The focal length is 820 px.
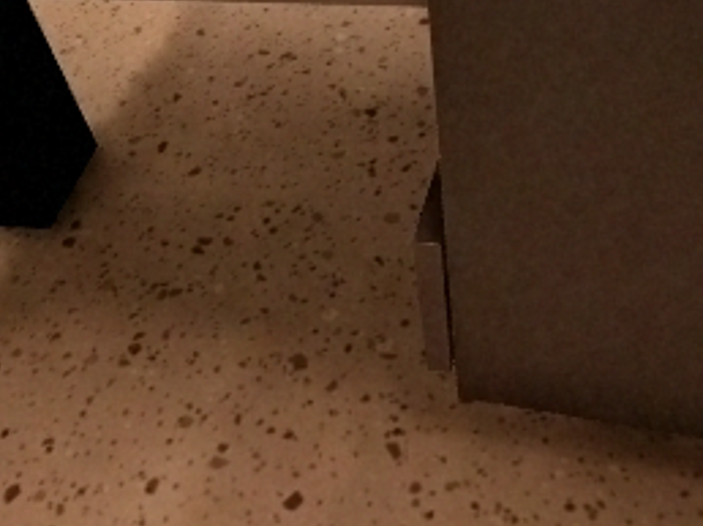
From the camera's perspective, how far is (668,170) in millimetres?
418

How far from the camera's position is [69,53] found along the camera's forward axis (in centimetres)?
116.3

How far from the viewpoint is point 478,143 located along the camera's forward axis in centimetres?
43.9

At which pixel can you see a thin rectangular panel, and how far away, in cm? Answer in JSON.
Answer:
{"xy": [429, 282], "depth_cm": 53.7}

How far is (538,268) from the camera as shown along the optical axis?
0.501m

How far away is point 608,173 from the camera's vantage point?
43.0 centimetres

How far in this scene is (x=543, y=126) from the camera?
41.9 centimetres

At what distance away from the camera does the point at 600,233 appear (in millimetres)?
464

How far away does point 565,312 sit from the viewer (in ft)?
1.724
